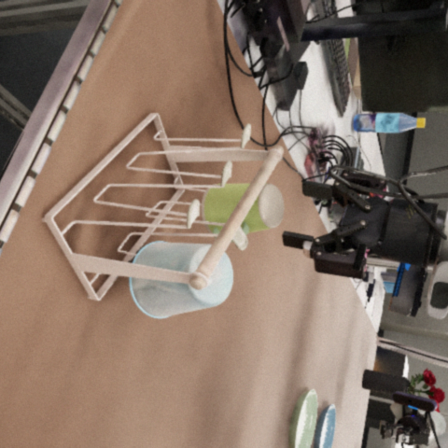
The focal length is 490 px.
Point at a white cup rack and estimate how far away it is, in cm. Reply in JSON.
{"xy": [230, 153], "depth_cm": 64.9}
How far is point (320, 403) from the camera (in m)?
1.631
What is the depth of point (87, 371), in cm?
59.3
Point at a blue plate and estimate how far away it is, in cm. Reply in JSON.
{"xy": [329, 414], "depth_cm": 172.5}
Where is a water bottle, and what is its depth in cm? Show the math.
Pixel: (364, 123)
Edges: (353, 122), (424, 122)
Span in pixels = 424 - 353 = 71 px
Real span ~ 23.3 cm
Distance = focal length * real span / span in pixels = 490 * 23.3 / 71 = 160.8 cm
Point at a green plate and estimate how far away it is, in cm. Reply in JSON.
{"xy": [302, 421], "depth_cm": 144.6}
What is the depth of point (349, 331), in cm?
195.1
